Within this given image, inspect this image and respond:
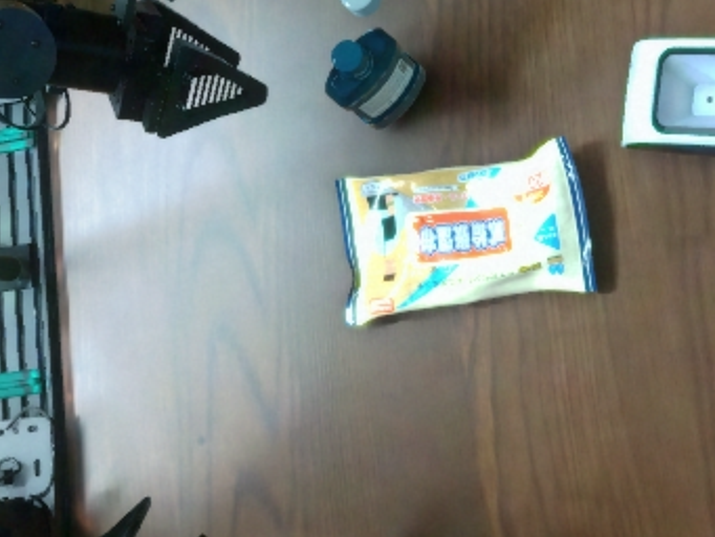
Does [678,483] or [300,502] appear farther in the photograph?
[300,502]

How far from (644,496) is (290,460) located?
313 mm

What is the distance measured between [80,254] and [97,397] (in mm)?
136

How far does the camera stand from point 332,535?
1.04 m

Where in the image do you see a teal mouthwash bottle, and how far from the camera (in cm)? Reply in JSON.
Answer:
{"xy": [372, 89], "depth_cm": 92.2}

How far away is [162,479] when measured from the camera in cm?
108.5

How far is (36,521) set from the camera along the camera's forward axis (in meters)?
1.05

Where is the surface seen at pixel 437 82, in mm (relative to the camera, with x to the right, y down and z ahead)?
(73, -171, 1034)

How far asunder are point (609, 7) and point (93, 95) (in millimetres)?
507

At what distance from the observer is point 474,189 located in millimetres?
991

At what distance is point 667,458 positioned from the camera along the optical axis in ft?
3.17

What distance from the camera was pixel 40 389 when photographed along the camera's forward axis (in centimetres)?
109.2

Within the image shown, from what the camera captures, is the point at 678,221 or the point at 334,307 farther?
the point at 334,307

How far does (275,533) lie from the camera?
1054 mm

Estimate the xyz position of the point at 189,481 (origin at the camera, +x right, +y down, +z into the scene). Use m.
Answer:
(-0.152, 0.192, 1.078)

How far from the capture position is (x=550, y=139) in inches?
39.52

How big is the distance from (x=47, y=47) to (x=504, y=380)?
1.629 ft
